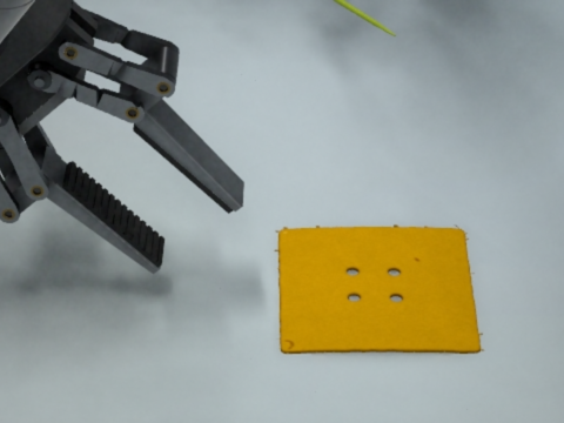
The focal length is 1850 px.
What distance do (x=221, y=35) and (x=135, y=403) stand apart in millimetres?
325

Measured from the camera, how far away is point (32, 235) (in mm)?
924

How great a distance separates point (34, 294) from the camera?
0.886m

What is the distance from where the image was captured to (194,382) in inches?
32.91

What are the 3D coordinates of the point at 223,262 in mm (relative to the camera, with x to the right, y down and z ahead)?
(-29, 25, 909)

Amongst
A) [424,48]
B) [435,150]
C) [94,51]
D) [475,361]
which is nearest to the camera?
[94,51]

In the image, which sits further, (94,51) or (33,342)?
(33,342)

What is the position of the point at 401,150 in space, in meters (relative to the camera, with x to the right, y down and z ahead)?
(0.064, -0.032, 0.991)

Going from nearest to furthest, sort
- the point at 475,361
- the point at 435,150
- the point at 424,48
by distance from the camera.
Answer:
the point at 475,361
the point at 435,150
the point at 424,48

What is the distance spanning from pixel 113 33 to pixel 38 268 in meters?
0.139

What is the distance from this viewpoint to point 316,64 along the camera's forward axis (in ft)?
3.486

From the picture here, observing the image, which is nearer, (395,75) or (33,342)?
(33,342)

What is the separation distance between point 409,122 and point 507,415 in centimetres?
23.9

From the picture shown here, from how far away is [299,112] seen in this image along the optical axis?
102.1cm

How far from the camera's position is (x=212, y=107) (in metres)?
1.023

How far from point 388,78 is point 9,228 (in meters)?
0.247

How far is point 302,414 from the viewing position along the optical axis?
820 mm

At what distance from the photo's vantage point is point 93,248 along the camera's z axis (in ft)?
3.006

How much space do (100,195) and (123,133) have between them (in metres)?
0.140

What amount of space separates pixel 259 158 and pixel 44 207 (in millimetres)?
119

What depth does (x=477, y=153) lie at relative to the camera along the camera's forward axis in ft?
3.250

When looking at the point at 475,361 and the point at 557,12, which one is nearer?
the point at 475,361

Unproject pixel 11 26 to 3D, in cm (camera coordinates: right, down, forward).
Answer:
(-6.6, -4.5, 45.2)
